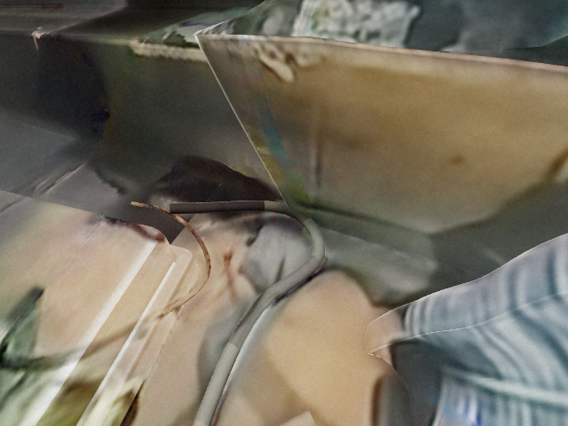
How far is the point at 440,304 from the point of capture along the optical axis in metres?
0.17

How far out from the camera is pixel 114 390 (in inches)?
7.34

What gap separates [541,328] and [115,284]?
0.572 ft

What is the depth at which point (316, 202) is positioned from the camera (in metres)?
0.25

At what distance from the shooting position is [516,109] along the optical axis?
139 millimetres

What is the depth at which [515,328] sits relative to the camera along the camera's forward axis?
143mm

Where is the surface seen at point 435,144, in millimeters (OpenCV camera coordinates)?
(64, -35, 166)

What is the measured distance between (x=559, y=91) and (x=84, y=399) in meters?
0.23

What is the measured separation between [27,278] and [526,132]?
0.812 feet

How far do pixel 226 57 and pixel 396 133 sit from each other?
0.09m

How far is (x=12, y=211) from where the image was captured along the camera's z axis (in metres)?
0.22

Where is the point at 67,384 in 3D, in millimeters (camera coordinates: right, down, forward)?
(-99, 71, 163)

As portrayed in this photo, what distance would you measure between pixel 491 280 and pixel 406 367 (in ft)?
0.26

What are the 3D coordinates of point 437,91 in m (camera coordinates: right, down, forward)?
(0.058, -0.051, 0.142)

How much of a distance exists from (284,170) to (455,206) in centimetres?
9.4

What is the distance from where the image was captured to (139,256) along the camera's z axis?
19.8cm

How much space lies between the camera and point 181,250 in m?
0.24

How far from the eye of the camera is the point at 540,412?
141 millimetres
